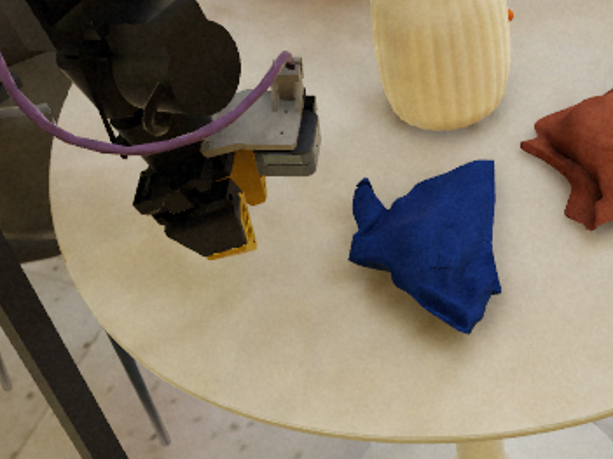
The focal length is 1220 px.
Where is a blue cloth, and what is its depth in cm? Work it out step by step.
Position in the image: (439, 234)
Edges: (349, 253), (492, 246)
Size in pixels = sqrt((492 - 349)^2 + (253 - 246)^2) = 143 px
Physical size ≈ 10.9 cm
Depth = focal length * physical size / size in pixels = 1220 * 10.9 / 143 = 93.0 cm
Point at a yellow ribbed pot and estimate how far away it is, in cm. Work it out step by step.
Position in the image: (460, 72)
Edges: (372, 31), (508, 20)
Size in pixels = sqrt((508 - 372)^2 + (31 - 20)^2) = 136 px
Physical size ≈ 10.9 cm
Depth = focal length * physical size / size in pixels = 1220 * 10.9 / 136 = 97.8 cm
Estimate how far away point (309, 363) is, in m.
0.92
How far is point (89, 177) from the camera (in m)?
1.08
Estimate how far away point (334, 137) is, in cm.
105.8
